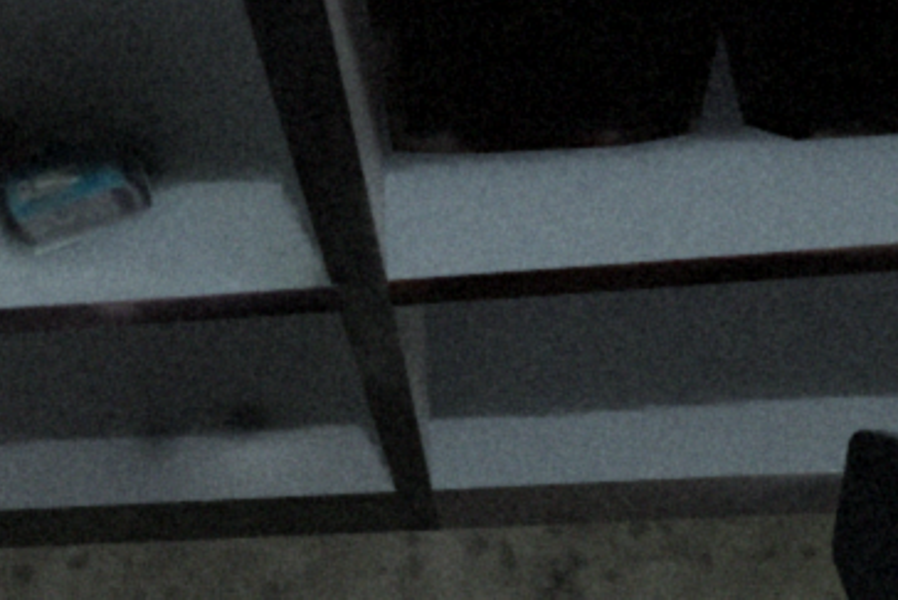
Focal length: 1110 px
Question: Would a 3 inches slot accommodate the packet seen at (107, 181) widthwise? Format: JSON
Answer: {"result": true}

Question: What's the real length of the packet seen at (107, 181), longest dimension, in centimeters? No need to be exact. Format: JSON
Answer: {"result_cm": 7}

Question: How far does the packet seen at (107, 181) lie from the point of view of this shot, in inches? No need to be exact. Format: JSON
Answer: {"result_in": 21}

